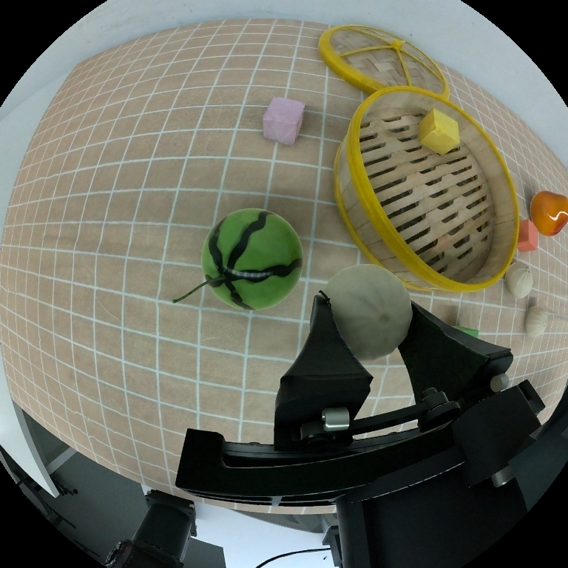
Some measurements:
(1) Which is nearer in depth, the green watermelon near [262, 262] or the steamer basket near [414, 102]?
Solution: green watermelon
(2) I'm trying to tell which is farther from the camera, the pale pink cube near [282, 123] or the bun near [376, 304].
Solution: pale pink cube
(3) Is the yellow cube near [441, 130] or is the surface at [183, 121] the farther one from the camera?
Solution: surface at [183, 121]
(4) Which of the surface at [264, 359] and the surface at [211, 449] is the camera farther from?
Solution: surface at [264, 359]
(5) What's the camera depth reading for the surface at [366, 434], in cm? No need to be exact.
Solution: 22
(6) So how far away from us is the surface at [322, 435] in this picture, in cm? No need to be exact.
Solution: 5
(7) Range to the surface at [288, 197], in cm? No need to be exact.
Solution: 21
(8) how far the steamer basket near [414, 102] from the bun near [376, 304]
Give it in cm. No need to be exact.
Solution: 25
